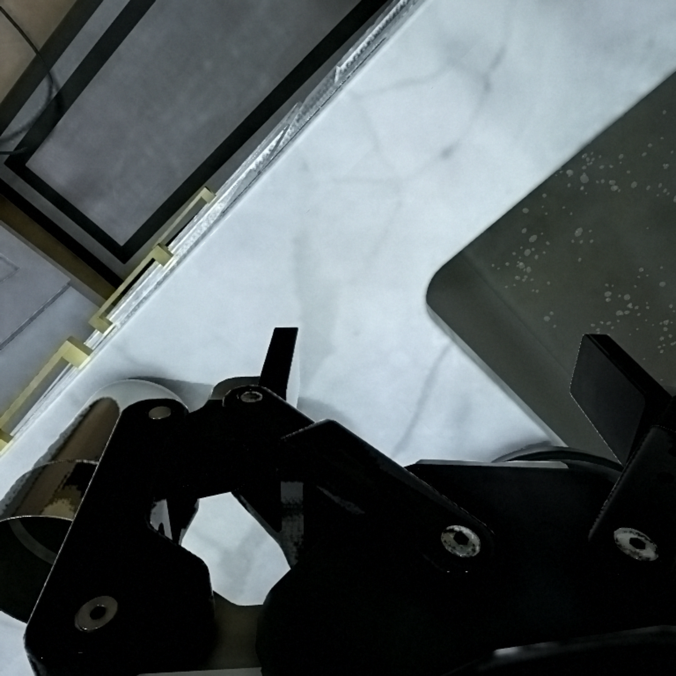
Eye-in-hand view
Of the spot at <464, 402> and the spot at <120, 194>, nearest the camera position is the spot at <464, 402>.
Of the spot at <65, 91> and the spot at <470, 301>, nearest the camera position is the spot at <470, 301>.
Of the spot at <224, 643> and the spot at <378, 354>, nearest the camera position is the spot at <224, 643>.
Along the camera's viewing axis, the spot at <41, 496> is 19 centimeters out.
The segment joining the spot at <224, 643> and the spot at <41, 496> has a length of 15 centimeters.
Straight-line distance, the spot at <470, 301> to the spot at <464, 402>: 11 centimeters.
